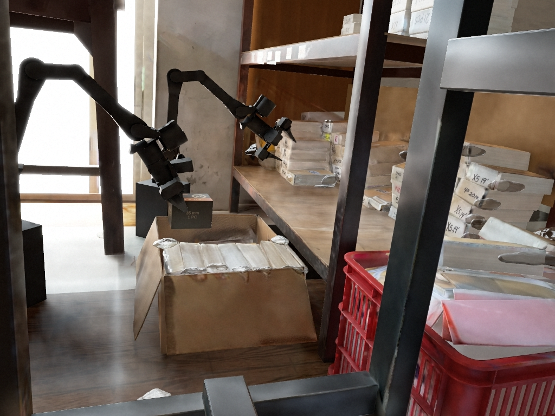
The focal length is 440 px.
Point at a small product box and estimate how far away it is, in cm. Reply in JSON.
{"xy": [177, 221], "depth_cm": 119.3}
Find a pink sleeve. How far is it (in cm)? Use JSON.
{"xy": [473, 327], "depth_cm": 59.6}
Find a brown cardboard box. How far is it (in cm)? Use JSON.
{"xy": [232, 315], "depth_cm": 91.3}
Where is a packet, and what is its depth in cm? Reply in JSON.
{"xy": [174, 249], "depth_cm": 103.9}
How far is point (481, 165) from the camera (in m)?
1.042
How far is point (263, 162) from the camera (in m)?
1.969
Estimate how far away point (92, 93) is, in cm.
103.6
